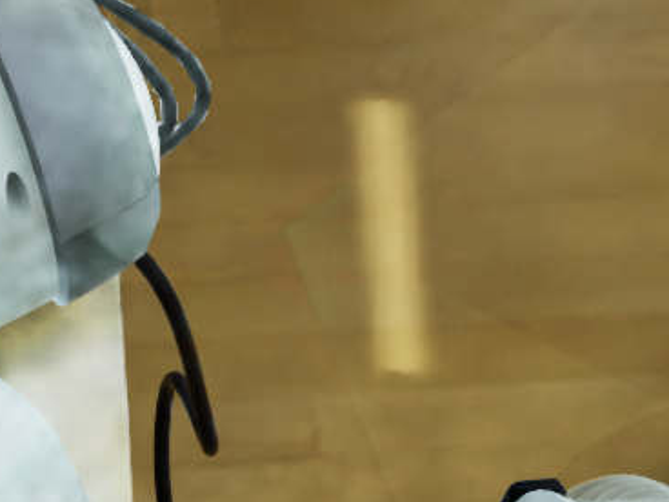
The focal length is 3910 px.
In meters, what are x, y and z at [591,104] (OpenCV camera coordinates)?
(0.191, -0.109, 2.907)

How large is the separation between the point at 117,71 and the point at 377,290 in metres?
1.64

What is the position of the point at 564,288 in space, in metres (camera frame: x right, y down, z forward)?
(0.165, 0.027, 2.808)

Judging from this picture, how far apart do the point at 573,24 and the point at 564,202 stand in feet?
0.55

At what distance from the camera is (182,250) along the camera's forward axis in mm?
2832

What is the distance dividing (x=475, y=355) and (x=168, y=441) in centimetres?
59.7

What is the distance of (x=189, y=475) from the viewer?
8.912ft

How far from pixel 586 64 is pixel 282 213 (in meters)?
0.27

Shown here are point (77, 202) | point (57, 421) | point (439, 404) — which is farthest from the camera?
point (439, 404)

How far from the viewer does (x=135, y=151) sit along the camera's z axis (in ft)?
3.84

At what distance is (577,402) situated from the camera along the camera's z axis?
9.018 feet

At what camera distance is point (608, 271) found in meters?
2.82

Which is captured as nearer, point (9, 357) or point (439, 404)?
point (9, 357)

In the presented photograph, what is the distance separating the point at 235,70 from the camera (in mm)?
2931

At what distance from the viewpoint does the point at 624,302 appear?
279.9 centimetres

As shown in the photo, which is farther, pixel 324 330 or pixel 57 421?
pixel 324 330

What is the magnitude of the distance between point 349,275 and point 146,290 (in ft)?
0.48

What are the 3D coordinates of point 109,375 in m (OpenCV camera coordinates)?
(-0.108, 0.060, 1.890)

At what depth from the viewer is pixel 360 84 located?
292.1cm

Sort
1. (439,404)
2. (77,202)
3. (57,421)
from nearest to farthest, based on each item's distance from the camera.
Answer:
(77,202)
(57,421)
(439,404)

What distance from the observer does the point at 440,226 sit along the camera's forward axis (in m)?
2.84

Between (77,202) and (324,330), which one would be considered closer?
(77,202)

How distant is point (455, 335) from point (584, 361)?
0.308ft
